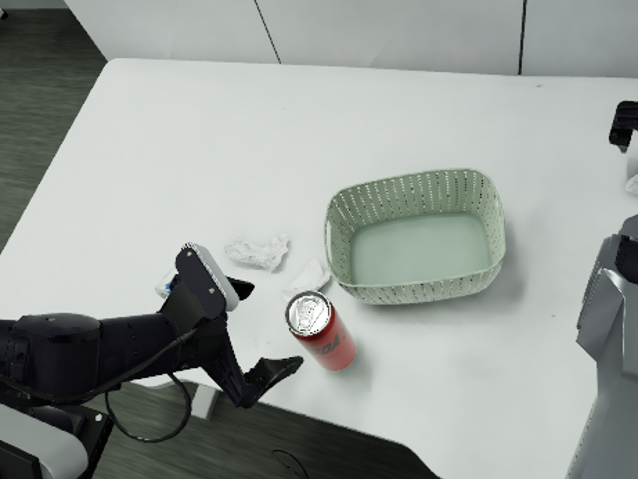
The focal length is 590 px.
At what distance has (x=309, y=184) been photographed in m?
0.909

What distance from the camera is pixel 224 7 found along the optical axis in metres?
0.961

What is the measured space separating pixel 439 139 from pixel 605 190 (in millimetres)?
235

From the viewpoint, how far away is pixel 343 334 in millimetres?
693

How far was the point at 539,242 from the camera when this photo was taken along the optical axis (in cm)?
77.6

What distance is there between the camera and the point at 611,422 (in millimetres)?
391

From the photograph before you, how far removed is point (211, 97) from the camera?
105.2 centimetres

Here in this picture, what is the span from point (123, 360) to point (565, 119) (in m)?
0.684

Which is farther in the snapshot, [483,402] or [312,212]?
[312,212]

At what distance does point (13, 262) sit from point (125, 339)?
62.7cm

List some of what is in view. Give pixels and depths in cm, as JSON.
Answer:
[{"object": "green basket", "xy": [424, 256], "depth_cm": 80.3}, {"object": "soda can", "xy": [339, 353], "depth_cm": 70.7}]

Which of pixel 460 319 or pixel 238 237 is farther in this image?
pixel 238 237

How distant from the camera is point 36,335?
0.439 m

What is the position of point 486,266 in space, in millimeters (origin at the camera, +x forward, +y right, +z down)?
(775, 217, 35)

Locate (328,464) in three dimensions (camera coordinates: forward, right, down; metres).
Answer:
(1.432, 0.023, 0.548)

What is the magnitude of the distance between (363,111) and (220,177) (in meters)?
0.255

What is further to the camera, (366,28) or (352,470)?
(352,470)

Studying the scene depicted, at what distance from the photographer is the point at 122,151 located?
1.047 m
